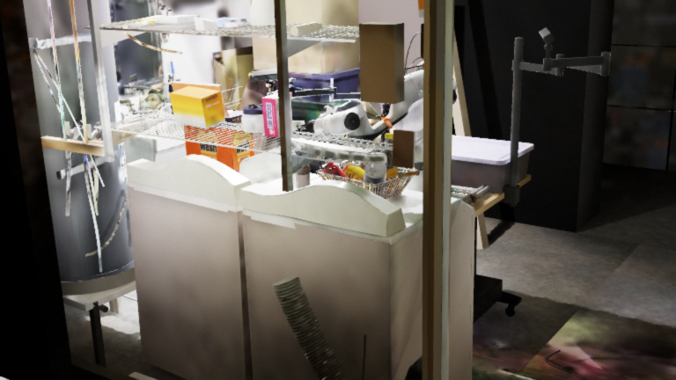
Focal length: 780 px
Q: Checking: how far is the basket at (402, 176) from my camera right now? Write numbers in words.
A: two hundred ninety-three centimetres
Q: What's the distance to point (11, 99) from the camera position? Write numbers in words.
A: three hundred six centimetres
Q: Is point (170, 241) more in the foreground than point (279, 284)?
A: no
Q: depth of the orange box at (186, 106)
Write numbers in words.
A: two hundred ninety-six centimetres
